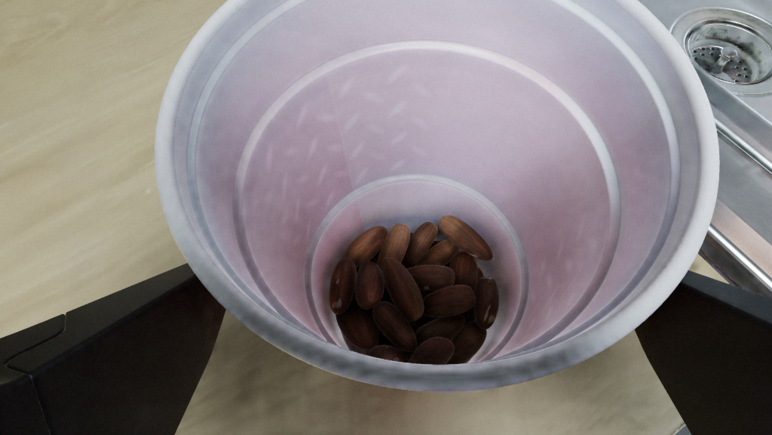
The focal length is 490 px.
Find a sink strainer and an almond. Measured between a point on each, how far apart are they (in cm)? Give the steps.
Sink strainer: pixel (736, 48), depth ≈ 49.9 cm
Almond: pixel (392, 272), depth ≈ 16.9 cm
Difference in the image plane ≈ 40.3 cm
Depth difference = 49.9 - 16.9 = 33.0 cm
Total distance = √(difference in the image plane² + depth difference²) = √(40.3² + 33.0²) = 52.1 cm
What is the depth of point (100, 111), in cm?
24.5
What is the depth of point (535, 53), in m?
0.118
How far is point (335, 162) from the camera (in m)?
0.152
